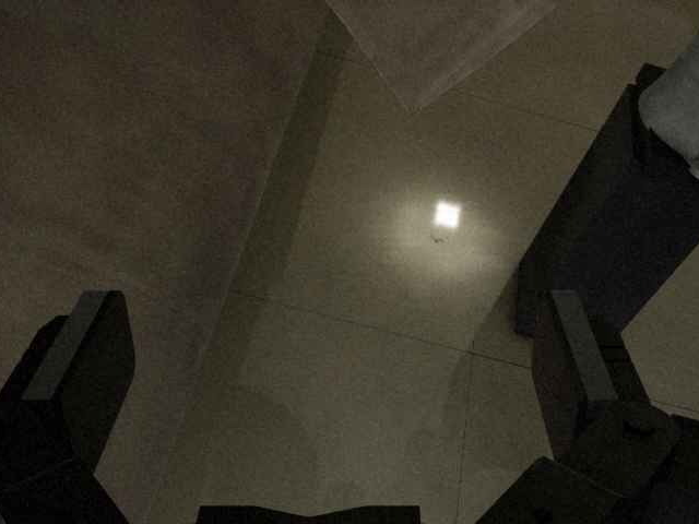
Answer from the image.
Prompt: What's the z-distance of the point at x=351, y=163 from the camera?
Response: around 1400mm

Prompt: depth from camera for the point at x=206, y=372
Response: around 1115mm

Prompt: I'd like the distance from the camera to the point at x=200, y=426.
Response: around 1068mm

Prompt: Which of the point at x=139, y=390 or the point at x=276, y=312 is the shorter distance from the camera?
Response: the point at x=139, y=390

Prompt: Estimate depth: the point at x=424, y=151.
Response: around 1453mm

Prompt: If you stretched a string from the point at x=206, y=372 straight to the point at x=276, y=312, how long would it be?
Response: around 140mm

